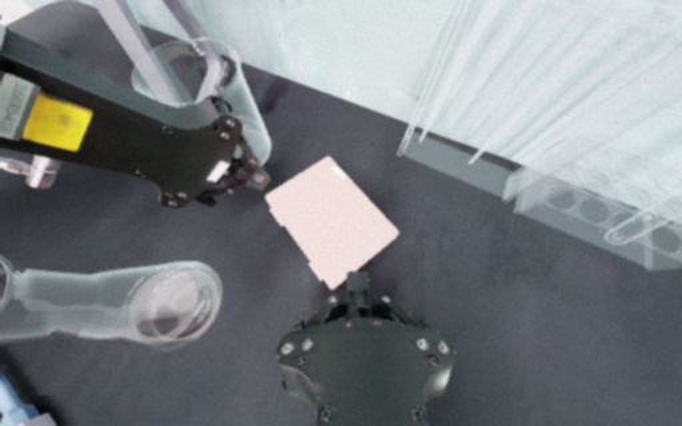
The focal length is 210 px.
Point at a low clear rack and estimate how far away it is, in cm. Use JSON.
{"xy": [604, 213], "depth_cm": 26.7}
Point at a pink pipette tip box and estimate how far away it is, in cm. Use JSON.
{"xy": [341, 229], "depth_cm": 20.5}
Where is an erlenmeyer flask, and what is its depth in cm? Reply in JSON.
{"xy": [96, 310], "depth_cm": 12.9}
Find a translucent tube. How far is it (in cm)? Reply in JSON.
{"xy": [634, 83], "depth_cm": 14.7}
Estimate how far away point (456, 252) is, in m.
0.254
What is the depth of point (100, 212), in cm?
26.6
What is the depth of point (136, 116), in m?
0.112
